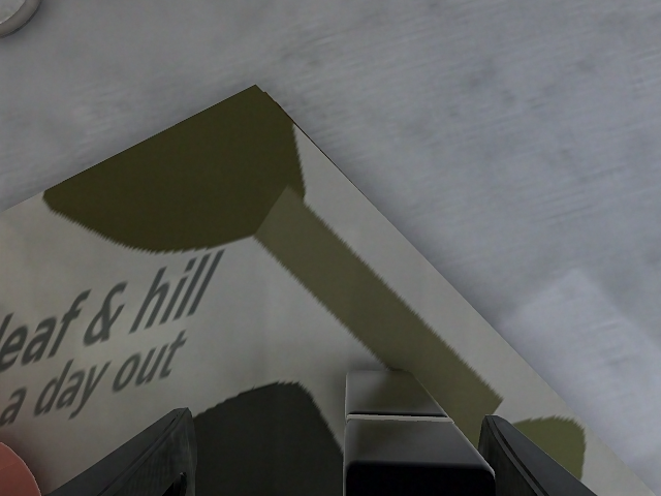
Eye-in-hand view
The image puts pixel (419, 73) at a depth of 6.8 inches.
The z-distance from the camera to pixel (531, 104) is 6.7 inches.
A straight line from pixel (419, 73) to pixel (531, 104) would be 1.7 inches long.
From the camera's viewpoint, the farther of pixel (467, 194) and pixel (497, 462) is pixel (467, 194).
